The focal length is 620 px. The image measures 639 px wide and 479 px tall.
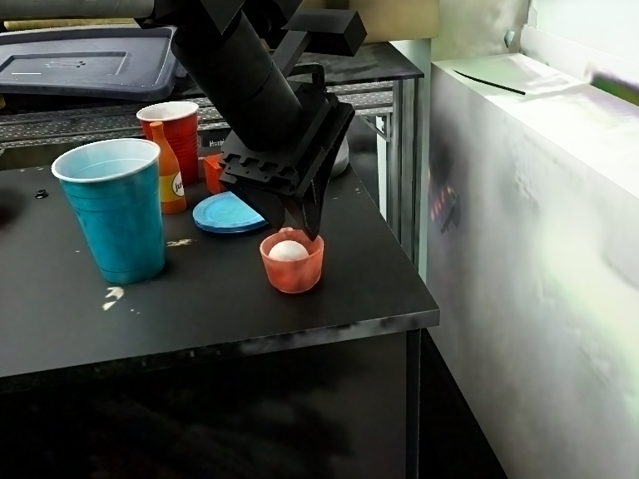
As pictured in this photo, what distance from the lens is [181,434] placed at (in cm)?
56.1

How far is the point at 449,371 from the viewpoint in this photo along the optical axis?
1.479m

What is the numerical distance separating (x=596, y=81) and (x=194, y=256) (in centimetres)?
79.6

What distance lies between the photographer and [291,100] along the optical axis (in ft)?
1.579

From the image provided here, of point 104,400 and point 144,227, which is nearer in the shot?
point 104,400

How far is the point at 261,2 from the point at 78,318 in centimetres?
32.2

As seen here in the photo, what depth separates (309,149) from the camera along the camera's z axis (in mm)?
505

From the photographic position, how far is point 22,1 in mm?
304

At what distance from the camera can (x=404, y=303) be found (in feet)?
1.801

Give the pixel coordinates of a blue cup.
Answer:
(131, 227)

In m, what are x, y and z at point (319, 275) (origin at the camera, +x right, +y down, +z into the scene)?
(0.000, 0.034, 0.577)

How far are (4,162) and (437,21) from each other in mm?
869

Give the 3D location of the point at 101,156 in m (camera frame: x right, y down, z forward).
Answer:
(-0.217, -0.083, 0.619)

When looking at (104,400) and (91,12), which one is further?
(104,400)

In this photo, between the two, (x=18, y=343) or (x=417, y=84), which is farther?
(x=417, y=84)

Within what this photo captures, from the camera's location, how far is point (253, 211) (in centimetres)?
71.6

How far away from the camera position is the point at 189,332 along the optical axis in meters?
0.533

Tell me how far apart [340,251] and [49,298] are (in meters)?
0.288
